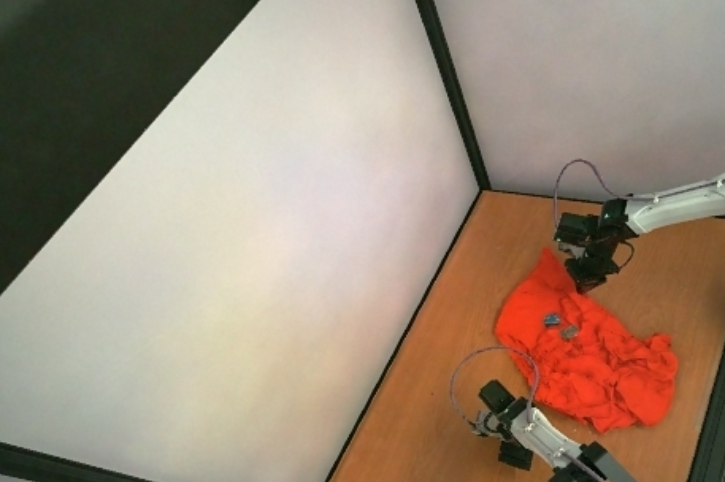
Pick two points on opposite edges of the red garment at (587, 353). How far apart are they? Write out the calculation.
Real size ≈ 28.3 cm
Endpoints: (548, 407), (615, 316)
Size in the image = √((615 − 548)² + (407 − 316)²) = 113 px
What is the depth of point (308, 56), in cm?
88.6
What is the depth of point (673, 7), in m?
0.863
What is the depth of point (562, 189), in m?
1.426
